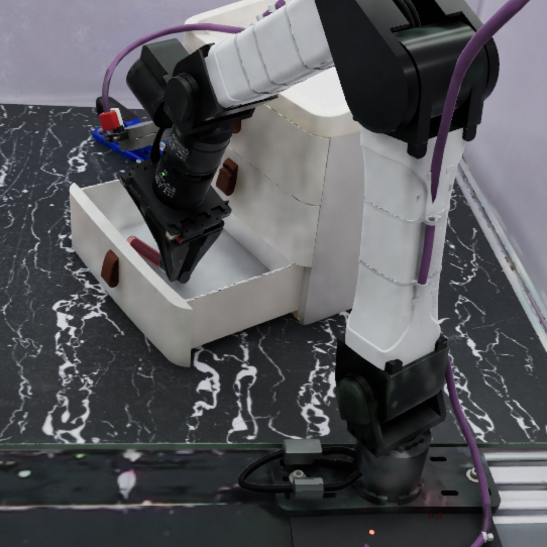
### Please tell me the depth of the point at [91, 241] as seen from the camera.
roughly 1012 mm

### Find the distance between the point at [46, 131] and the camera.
roughly 1306 mm

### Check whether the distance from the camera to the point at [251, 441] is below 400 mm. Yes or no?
no

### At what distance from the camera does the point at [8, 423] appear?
roughly 836 mm

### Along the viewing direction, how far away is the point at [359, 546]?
roughly 757 mm

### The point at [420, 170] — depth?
roughly 627 mm

